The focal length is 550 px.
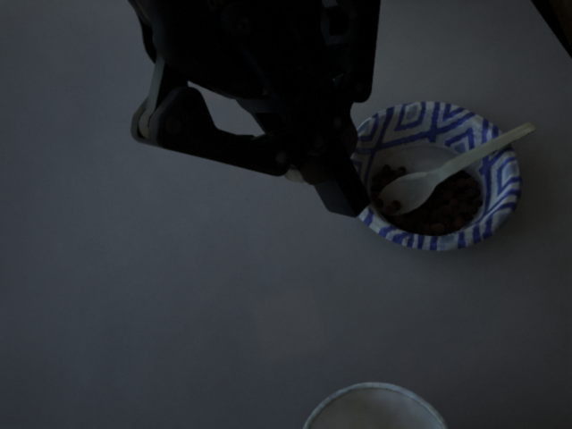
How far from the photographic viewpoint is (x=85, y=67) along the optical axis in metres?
0.63

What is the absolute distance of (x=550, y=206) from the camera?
0.49 m

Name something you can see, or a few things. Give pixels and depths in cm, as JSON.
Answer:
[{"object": "coffee beans", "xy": [467, 191], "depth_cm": 49.0}, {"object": "spoon", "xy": [402, 197], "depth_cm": 49.2}]

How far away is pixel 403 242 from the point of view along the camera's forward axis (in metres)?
0.44

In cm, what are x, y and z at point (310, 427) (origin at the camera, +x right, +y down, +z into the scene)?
(1.4, 11.9, 30.9)

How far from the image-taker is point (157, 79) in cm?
19.8

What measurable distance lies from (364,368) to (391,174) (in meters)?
0.18

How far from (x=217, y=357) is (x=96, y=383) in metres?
0.10

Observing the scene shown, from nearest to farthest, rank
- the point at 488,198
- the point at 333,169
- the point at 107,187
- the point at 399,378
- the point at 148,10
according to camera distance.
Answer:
the point at 148,10 < the point at 333,169 < the point at 399,378 < the point at 488,198 < the point at 107,187

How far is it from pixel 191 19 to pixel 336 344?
12.38 inches

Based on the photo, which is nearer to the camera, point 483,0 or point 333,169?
point 333,169

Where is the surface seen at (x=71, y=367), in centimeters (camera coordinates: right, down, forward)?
(-17.7, 12.6, 45.5)

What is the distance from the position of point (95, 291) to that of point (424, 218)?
29.6cm

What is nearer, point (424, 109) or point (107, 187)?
point (424, 109)

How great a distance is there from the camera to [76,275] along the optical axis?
0.50 metres

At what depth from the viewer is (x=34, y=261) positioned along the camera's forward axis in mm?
507

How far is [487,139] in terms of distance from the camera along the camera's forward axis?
19.30 inches

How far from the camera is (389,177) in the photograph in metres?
0.51
